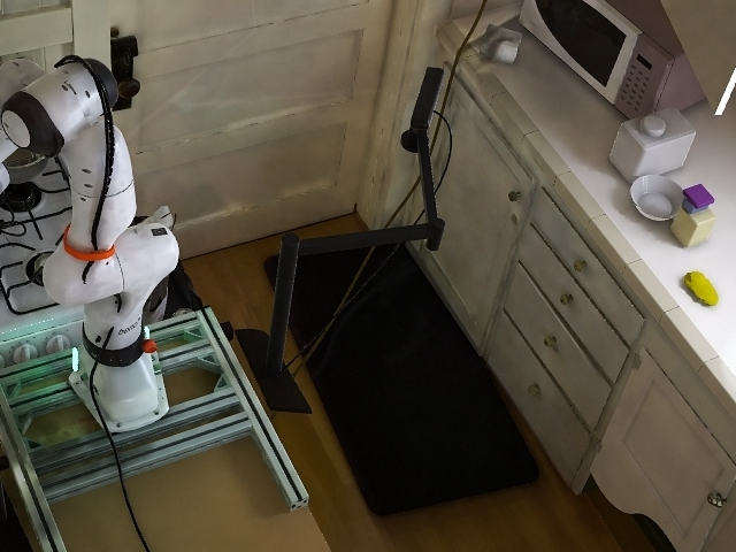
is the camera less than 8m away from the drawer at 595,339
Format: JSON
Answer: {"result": true}
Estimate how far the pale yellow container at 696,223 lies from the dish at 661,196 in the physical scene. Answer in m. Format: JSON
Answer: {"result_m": 0.18}
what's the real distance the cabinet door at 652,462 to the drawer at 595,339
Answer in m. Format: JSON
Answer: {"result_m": 0.34}
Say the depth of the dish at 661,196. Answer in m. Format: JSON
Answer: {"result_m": 3.24}
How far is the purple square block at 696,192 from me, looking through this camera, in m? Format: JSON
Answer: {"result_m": 3.09}
